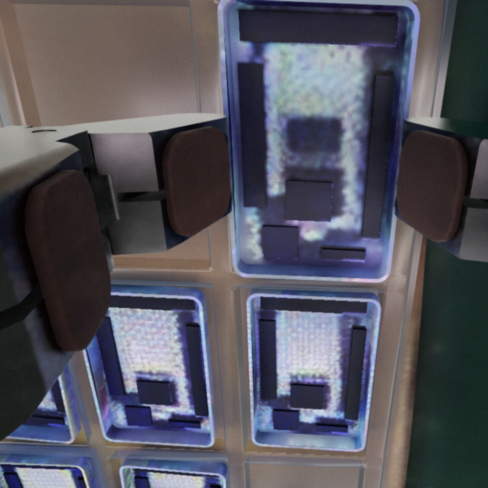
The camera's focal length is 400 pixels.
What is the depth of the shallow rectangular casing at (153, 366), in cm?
21.9
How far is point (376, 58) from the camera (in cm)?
13.8
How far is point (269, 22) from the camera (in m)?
0.133
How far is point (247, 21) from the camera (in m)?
0.133
